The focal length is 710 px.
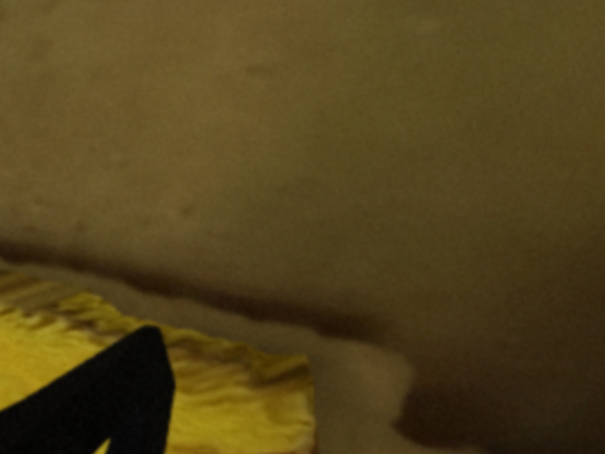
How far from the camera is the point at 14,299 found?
23.2 centimetres

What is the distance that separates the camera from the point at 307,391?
0.224 m

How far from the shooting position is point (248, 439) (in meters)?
0.230

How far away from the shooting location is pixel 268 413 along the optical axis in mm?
224

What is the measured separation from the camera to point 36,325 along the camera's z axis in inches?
9.06

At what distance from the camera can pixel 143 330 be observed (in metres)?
0.115

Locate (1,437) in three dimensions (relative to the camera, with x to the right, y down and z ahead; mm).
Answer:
(-36, 24, 77)

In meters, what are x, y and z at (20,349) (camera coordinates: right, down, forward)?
(-0.101, 0.042, 0.238)

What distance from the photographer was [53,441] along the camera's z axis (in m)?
0.083

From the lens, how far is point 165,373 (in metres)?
0.120

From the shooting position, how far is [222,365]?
0.226m
